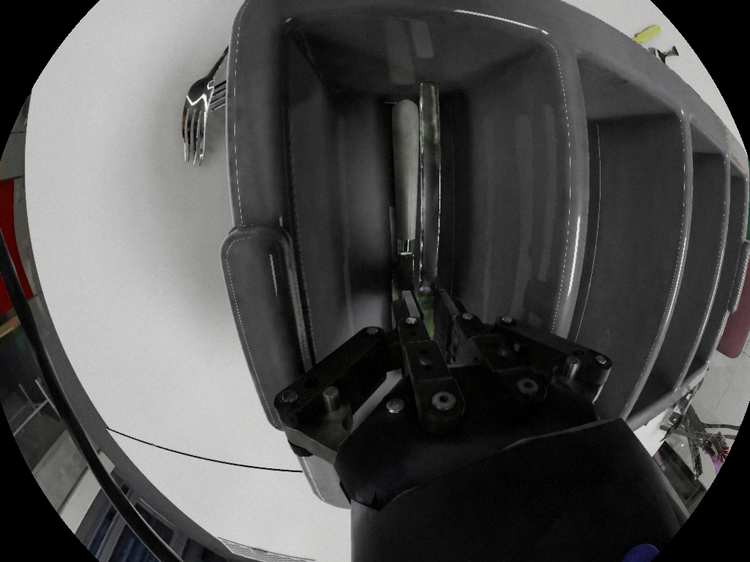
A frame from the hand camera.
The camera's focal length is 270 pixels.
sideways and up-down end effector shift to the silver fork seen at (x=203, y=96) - left: 5.8in, up: 5.8in
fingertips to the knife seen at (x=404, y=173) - left: 0.4in, up: 3.2in, forward: 1.0in
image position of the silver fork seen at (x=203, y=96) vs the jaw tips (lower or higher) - higher
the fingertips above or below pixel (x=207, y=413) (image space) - above
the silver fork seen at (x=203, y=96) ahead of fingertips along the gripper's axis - 0.7in
